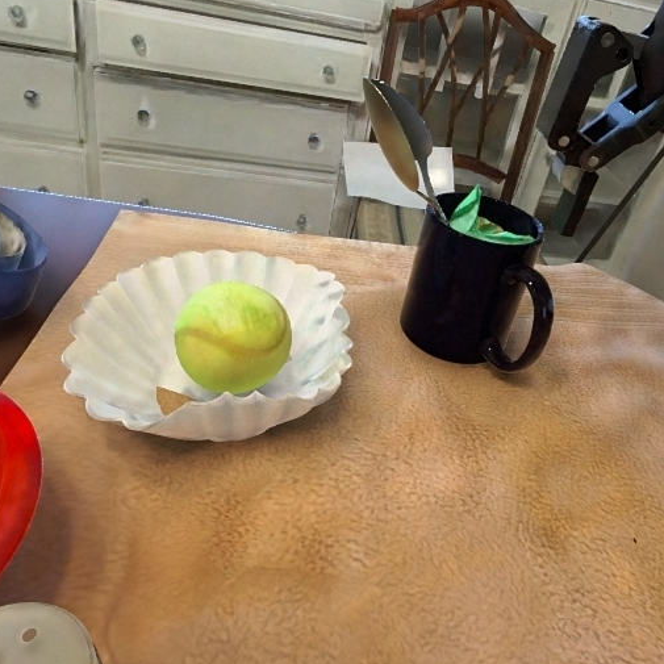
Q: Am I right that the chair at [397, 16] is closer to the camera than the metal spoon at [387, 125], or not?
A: no
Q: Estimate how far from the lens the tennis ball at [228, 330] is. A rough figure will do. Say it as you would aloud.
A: thirty-one centimetres
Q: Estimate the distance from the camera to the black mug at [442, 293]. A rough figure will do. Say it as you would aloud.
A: thirty-eight centimetres
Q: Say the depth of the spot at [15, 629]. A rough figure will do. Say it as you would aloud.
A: fourteen centimetres
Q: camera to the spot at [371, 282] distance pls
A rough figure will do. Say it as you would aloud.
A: forty-seven centimetres
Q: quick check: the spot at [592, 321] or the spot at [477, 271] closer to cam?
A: the spot at [477, 271]
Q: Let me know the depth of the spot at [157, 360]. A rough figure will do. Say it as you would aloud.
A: thirty-six centimetres
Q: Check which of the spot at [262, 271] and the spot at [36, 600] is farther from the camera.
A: the spot at [262, 271]
